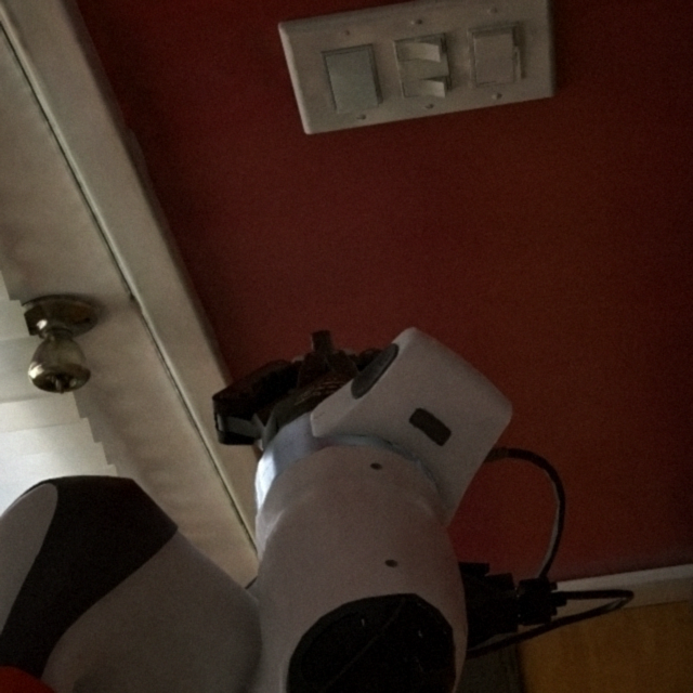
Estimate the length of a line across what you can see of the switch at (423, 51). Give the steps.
Actual size ≈ 2.9 cm
Opposite edges: (398, 56), (441, 49)
Size in pixels = √((441 - 398)² + (56 - 49)²) = 44 px
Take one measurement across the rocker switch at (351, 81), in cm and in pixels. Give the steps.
Actual size ≈ 2.7 cm
Opposite edges: (332, 85), (373, 77)
Size in pixels = √((373 - 332)² + (85 - 77)²) = 42 px
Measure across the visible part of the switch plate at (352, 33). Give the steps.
Actual size ≈ 17.0 cm
Opposite edges: (291, 78), (555, 37)
Size in pixels = √((555 - 291)² + (78 - 37)²) = 267 px
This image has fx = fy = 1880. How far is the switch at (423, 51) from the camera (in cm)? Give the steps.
Distance from the camera = focal length · actual size / size in pixels = 1880 · 2.9 / 44 = 123.9 cm
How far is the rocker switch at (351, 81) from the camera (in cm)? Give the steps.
Distance from the camera = focal length · actual size / size in pixels = 1880 · 2.7 / 42 = 120.9 cm
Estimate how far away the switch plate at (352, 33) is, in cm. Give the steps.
Distance from the camera = focal length · actual size / size in pixels = 1880 · 17.0 / 267 = 119.7 cm
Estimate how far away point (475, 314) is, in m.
1.547
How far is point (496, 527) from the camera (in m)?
2.001
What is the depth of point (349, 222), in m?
1.391
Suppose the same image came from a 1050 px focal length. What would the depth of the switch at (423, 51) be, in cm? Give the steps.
Distance from the camera = focal length · actual size / size in pixels = 1050 · 2.9 / 44 = 69.2 cm
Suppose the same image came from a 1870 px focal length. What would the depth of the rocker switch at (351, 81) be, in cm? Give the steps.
Distance from the camera = focal length · actual size / size in pixels = 1870 · 2.7 / 42 = 120.2 cm
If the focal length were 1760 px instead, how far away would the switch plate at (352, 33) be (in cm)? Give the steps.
Distance from the camera = focal length · actual size / size in pixels = 1760 · 17.0 / 267 = 112.1 cm
